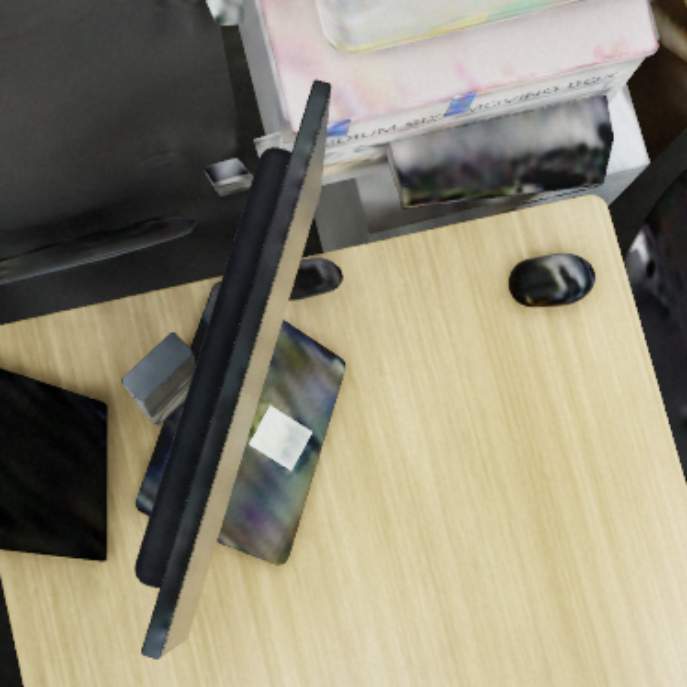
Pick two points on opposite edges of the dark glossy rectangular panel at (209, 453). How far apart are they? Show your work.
Real size ≈ 48.1 cm
Edges: (148, 657), (322, 81)
Size in pixels = √((322 − 148)² + (657 − 81)²) = 602 px
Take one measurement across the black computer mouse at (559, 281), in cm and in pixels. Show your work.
Real size ≈ 9.6 cm
Edges: (508, 281), (595, 281)
Size in pixels = 595 − 508 = 87 px
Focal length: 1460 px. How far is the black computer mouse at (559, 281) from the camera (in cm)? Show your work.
Depth = focal length × real size ÷ size in pixels = 1460 × 9.6 ÷ 87 = 161.1 cm
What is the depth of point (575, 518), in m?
1.61
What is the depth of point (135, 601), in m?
1.59
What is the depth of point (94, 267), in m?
1.96
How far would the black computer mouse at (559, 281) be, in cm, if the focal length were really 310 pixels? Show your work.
Depth = focal length × real size ÷ size in pixels = 310 × 9.6 ÷ 87 = 34.2 cm
